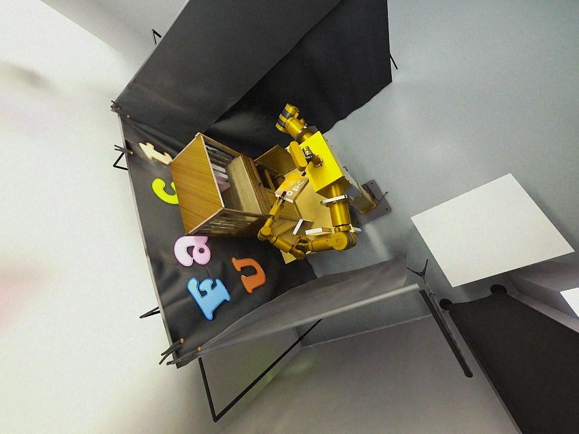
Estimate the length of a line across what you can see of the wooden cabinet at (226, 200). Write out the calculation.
Actual size ≈ 66.9 cm
Edges: (221, 236), (234, 150)
Size in the image = √((234 - 221)² + (236 - 150)²) = 87 px
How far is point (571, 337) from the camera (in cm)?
103.3
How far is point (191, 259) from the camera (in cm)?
139.8
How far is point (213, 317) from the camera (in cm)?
127.7
